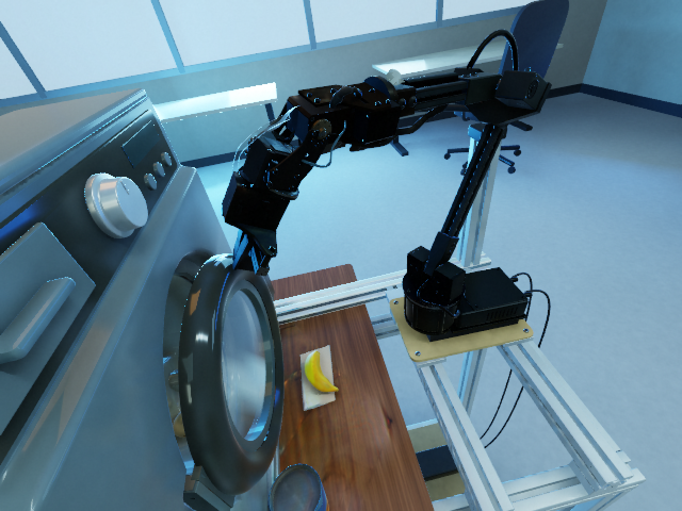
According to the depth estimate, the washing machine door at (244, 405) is 35.3 centimetres from the camera.
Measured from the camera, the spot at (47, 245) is 17.6 centimetres away.
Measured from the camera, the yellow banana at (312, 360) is 57.5 centimetres away.
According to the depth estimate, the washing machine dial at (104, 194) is 22.5 centimetres from the camera.
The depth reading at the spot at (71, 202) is 20.7 centimetres.
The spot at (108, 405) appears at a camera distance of 18.0 centimetres.
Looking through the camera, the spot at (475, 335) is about 54.4 centimetres away.
